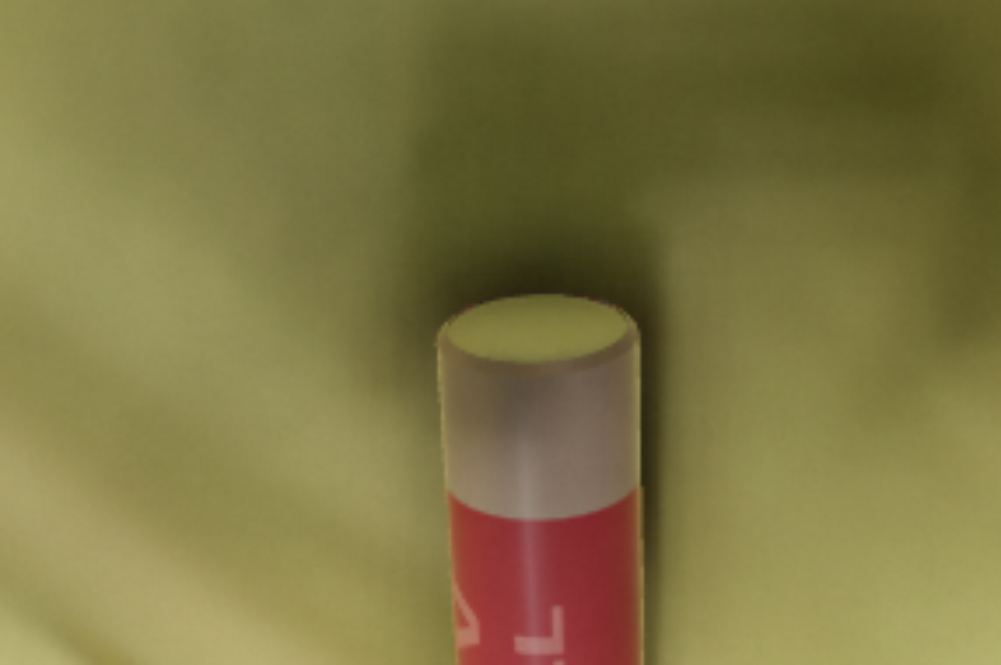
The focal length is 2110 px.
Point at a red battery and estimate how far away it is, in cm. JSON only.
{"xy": [544, 418], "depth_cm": 14.5}
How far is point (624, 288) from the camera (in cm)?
15.6
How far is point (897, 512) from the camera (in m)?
0.163
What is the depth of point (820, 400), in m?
0.160
